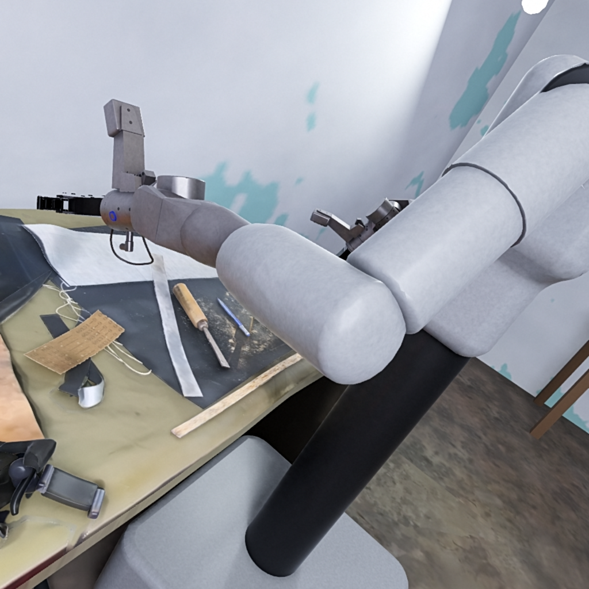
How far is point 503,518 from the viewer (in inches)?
76.47

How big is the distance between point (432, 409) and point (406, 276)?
87.21 inches

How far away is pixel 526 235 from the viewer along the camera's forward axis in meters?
0.42

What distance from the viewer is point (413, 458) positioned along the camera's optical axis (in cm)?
200.8

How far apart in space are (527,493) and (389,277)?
2213 millimetres

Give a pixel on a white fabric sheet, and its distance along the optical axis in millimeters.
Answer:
(102, 263), 1065 millimeters

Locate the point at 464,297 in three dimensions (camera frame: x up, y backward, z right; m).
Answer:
(-0.004, -0.680, 0.231)

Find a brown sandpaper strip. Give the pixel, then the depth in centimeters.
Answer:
(73, 355), 77.9 centimeters

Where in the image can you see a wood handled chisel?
(194, 317)

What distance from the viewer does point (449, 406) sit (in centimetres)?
253.6

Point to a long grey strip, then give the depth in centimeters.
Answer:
[163, 300], 106.8 centimeters

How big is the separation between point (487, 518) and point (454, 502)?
142mm

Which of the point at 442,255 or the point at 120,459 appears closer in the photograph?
the point at 442,255

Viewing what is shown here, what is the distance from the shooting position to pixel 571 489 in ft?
7.83

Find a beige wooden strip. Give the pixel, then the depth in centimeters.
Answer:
(184, 426), 77.0 centimeters

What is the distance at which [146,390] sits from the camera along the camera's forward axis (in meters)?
0.81

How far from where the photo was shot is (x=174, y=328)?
1.01 metres

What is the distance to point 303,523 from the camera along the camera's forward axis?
909 mm

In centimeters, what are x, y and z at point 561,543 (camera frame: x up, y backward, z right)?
(-98.4, -197.2, 105.2)

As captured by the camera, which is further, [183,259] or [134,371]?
[183,259]

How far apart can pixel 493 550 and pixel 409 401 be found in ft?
4.34

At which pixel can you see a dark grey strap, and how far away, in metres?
(69, 386), 0.723 metres

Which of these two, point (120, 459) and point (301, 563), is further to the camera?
point (301, 563)
